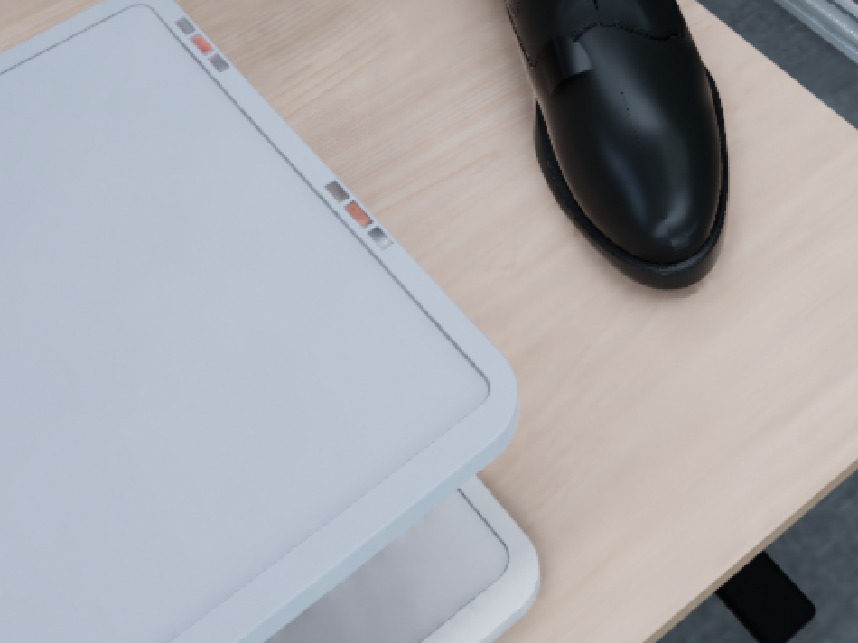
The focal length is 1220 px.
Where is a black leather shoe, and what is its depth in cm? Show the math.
Position in the image: (620, 145)
Edges: (525, 70), (686, 23)
Size in the image = √((686 - 525)² + (70 - 23)²) = 168 px
Physical size ≈ 9.0 cm
Depth = focal length · physical size / size in the image = 1220 · 9.0 / 168 = 65.4 cm
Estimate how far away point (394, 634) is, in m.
0.499
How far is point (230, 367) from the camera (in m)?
0.393
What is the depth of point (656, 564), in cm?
52.4
